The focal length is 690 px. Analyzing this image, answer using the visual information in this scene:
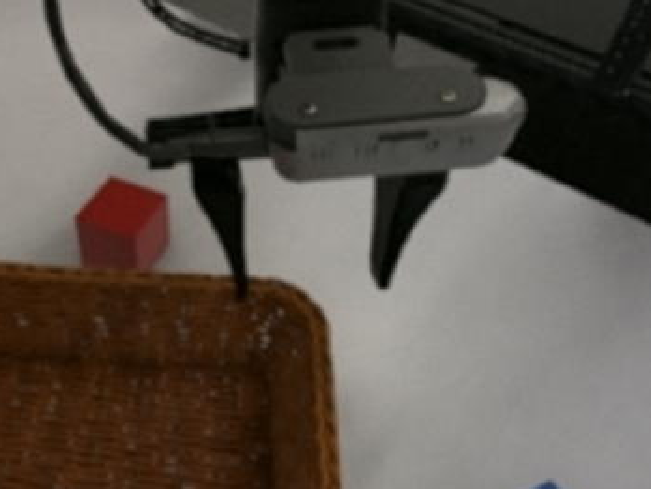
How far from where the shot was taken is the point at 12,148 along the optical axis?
54.5 centimetres

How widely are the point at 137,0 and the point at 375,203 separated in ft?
1.618

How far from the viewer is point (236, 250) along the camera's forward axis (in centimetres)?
33.6

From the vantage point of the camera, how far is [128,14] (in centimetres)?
71.5

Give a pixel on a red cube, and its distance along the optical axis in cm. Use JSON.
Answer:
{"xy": [128, 212], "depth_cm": 44.4}

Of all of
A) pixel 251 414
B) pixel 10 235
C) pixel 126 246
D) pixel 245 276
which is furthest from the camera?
pixel 10 235

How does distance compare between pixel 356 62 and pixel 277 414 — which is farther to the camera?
pixel 277 414

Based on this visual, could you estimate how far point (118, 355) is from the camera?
0.410 metres

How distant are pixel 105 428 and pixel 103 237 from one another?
0.421 feet

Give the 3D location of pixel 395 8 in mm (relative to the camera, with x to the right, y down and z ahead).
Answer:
(68, -238, 735)

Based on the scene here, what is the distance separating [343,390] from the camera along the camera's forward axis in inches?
16.94

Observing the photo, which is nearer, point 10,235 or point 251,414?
point 251,414

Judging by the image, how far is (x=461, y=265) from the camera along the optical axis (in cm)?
52.3

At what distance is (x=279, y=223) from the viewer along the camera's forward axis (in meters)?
0.526

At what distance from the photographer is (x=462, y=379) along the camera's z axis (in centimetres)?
45.0

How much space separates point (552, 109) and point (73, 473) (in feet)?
3.071

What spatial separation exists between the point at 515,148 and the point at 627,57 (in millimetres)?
381

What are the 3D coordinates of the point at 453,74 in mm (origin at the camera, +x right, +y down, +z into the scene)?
(43, -59, 253)
